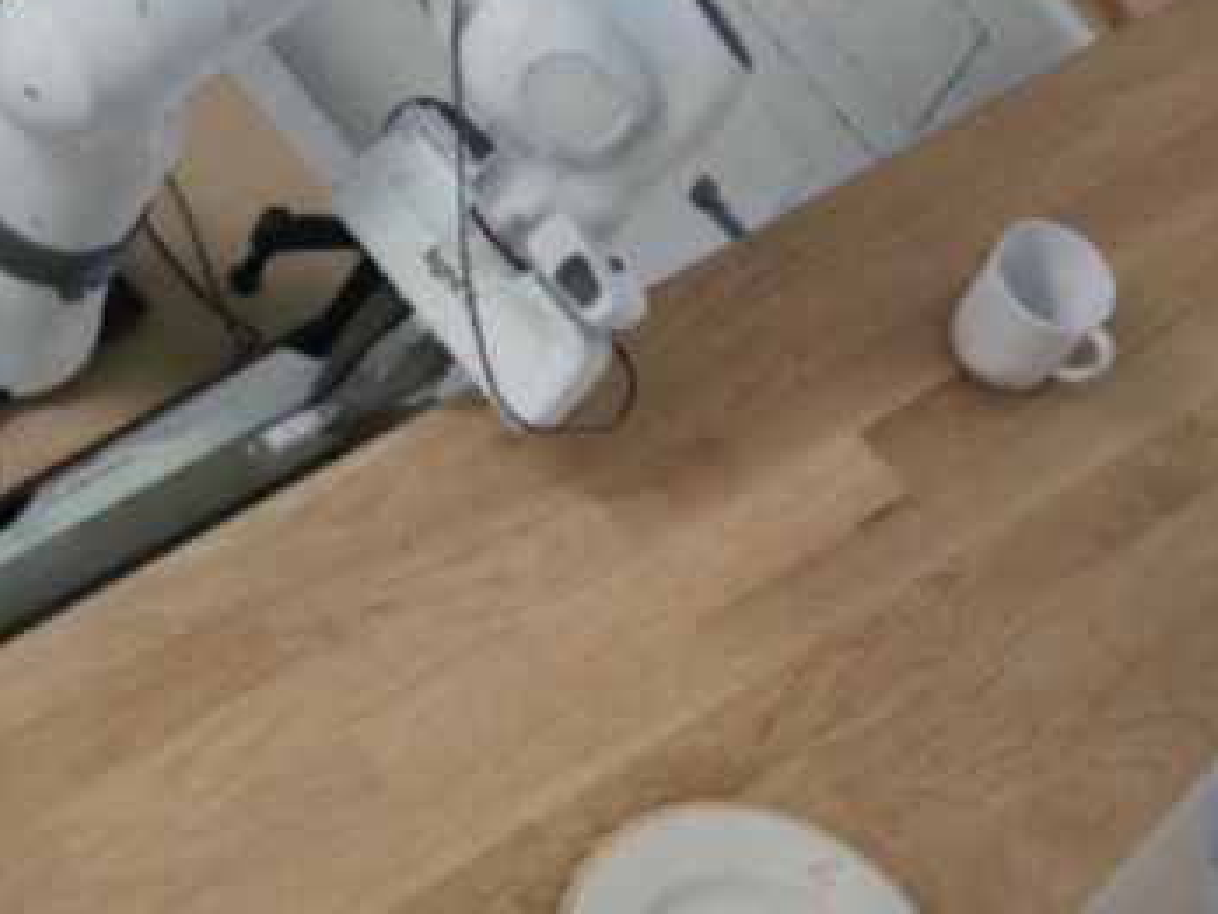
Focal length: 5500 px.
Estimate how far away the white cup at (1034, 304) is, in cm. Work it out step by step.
Physical span ≈ 10.5 cm
Edges: (1034, 220), (1034, 385)
Span in the image = 385 - 220 = 165 px
Depth = focal length · physical span / span in the image = 5500 · 10.5 / 165 = 350.0 cm
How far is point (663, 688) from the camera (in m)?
3.273
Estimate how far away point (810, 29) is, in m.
3.941
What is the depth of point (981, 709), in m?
3.359
